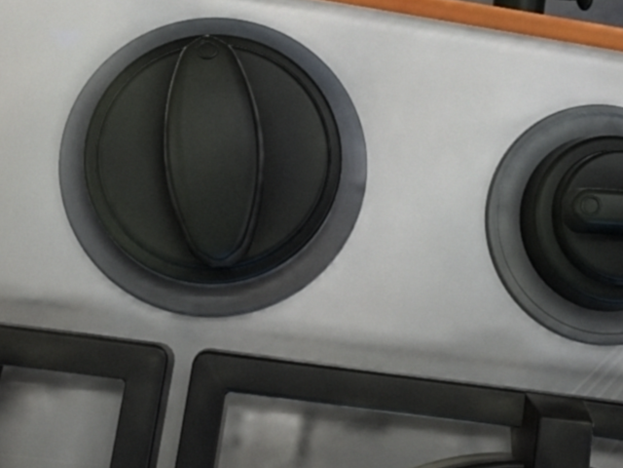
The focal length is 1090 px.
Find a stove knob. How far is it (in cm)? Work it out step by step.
Location: (180, 129)
Edge pixels: (82, 160), (342, 160)
Size in the image = 342 - 82 = 260 px
Real size ≈ 4.8 cm
Depth = focal length * real size / size in the image = 1090 * 4.8 / 260 = 20.1 cm
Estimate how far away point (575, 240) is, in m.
0.21
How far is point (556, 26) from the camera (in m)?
0.25
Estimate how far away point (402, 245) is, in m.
0.22
